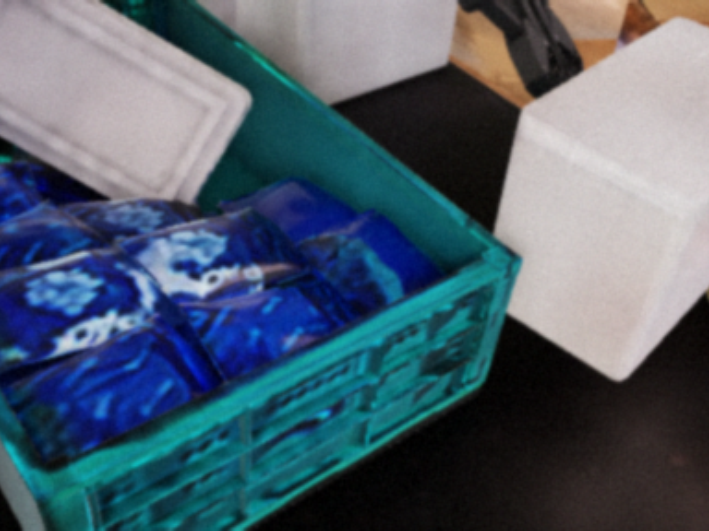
Question: How far back from the lens is the blue packet at column 28, row 299, in mm?
Answer: 668 millimetres

Question: Can you measure the white foam lids at column 67, row 89 to the blue packet at column 28, row 299, in mm?
Answer: 292 millimetres

Question: Pixel column 416, row 474 and the white foam lids at column 67, row 89: how much farther off is the second one, in mm?
Answer: 142 millimetres

Question: please estimate depth for pixel column 253, row 260
[mm]
Answer: 744 millimetres

Question: Tell me whether pixel column 591, row 220 is closer to the camera than pixel column 296, row 266. (Y/N)
Answer: Y

Question: So how far away from us is pixel column 148, row 11 in this picture, in mm?
Answer: 1032 millimetres

Question: Which is at a greater distance from the camera, pixel column 427, row 6 or pixel column 608, row 364?
Answer: pixel column 427, row 6

